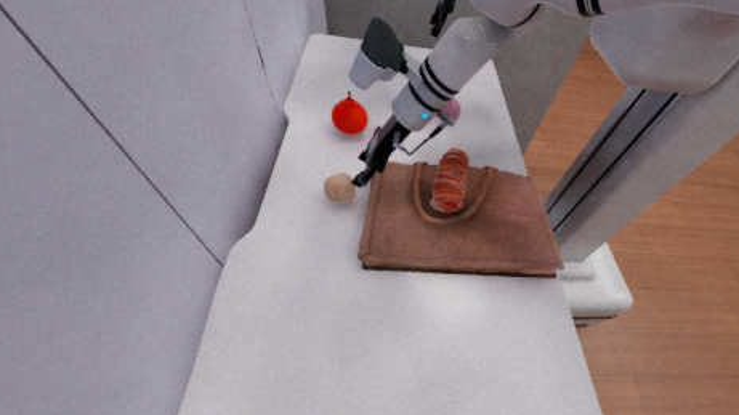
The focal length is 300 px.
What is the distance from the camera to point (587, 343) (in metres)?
1.082

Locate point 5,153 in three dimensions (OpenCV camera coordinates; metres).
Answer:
(-0.234, -0.032, 0.257)

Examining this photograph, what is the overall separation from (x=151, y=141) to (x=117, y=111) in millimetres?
47

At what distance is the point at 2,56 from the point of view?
261mm

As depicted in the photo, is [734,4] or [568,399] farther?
[568,399]

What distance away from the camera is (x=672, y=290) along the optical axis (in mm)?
1207

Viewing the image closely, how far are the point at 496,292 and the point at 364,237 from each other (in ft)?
0.838

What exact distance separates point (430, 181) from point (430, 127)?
0.699 ft

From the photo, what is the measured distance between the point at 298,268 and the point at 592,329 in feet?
4.339

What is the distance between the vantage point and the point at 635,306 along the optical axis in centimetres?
116.8

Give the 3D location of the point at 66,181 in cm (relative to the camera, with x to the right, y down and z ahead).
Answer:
(-23.3, -1.6, 29.6)

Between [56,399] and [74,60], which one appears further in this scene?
[74,60]

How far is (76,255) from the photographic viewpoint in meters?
0.298

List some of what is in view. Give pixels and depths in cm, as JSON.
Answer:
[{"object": "round red fruit", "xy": [356, 116], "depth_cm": 70.9}, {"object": "brown handbag", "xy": [504, 233], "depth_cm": 53.8}, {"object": "orange ridged cylinder", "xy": [452, 169], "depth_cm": 59.2}]

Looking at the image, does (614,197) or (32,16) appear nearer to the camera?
(32,16)

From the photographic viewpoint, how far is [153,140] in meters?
0.395

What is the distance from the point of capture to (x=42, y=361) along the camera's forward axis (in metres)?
0.264

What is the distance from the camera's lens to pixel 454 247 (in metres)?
0.529
